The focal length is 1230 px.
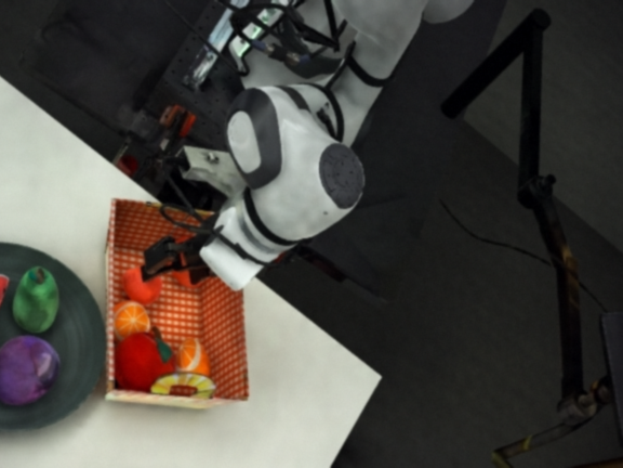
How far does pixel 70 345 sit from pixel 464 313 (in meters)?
1.487

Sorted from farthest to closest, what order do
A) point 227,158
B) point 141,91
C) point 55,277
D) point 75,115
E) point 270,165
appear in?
point 75,115
point 141,91
point 55,277
point 227,158
point 270,165

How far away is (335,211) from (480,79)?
26.77 inches

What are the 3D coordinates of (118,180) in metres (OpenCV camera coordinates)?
(-0.270, -0.075, 1.712)

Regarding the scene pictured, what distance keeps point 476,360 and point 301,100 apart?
1.574 m

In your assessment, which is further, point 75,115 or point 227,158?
point 75,115

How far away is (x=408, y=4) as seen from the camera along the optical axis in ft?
4.045

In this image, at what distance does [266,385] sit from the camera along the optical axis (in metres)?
1.669

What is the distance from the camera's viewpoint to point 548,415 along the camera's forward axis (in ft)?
9.387

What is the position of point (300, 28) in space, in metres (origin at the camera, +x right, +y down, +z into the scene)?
(-0.012, -0.221, 1.322)

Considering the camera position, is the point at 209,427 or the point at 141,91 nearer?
the point at 209,427

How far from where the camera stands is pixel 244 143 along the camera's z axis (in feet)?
4.476

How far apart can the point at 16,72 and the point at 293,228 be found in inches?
57.58

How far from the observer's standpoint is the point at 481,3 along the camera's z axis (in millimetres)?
2186

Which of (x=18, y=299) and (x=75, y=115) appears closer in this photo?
(x=18, y=299)

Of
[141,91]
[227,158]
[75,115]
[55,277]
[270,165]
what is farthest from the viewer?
[75,115]

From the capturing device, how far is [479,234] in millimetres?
3024

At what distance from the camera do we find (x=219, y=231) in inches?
55.27

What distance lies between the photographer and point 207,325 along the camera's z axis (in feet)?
5.382

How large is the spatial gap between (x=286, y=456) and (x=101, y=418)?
25.7cm

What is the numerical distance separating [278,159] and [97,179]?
438 millimetres

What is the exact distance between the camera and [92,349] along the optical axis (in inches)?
61.37

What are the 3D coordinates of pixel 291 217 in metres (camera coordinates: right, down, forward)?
(-0.022, -0.018, 1.352)
